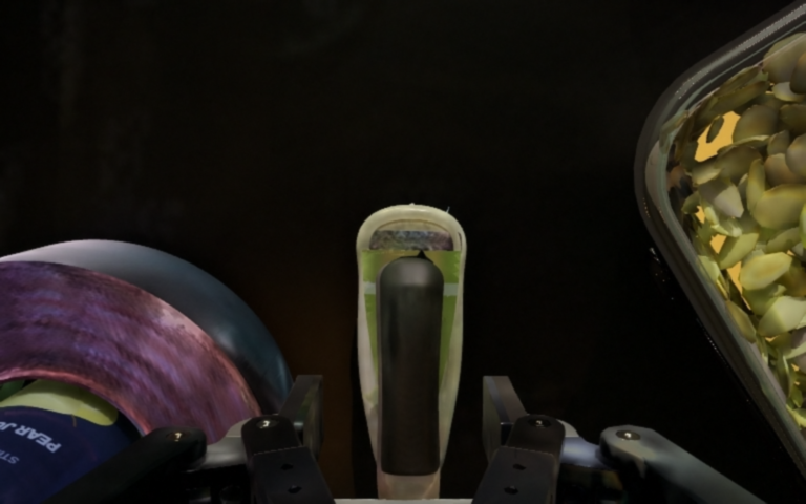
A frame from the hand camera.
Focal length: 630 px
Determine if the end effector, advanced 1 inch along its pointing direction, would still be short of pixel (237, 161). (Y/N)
Y

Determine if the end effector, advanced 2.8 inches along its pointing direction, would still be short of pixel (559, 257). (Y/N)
N

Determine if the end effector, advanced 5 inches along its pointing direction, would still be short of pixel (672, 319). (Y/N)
N

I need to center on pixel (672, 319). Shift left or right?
right

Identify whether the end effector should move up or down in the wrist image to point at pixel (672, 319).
up

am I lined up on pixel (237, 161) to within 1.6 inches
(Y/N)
N

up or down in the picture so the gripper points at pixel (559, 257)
up

